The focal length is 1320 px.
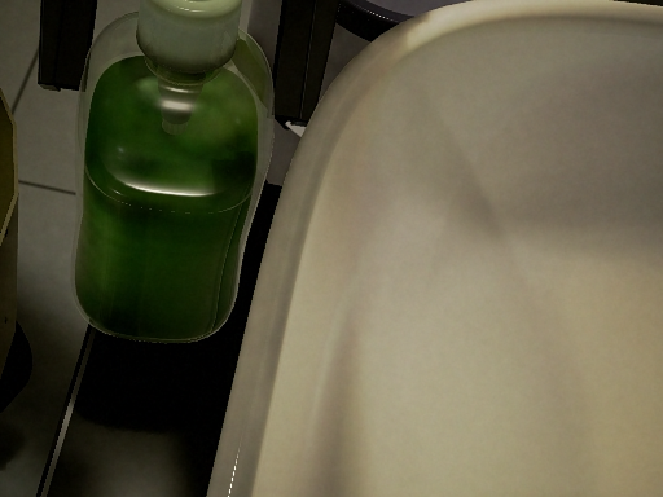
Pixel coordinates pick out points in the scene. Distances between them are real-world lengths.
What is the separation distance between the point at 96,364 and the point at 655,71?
0.609ft

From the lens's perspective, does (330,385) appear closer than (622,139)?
Yes

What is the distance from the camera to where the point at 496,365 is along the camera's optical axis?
14.10 inches

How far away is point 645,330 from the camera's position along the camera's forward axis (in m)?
0.370

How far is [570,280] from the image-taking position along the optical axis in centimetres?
36.8

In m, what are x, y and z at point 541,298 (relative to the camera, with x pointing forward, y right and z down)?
(0.366, 0.058, 0.014)

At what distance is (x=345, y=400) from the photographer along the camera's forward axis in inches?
12.50

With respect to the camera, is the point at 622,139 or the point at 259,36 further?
the point at 259,36

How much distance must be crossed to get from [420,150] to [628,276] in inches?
3.00

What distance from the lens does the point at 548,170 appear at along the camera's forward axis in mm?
363

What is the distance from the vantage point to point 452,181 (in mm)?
351

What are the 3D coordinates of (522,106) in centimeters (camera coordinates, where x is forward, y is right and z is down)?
(35.4, 5.1, -3.8)

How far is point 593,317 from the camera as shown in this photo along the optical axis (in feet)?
1.209

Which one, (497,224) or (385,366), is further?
(497,224)

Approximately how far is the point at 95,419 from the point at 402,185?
0.122m

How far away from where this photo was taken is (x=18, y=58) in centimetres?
158.6

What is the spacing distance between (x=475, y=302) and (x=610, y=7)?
0.086 meters
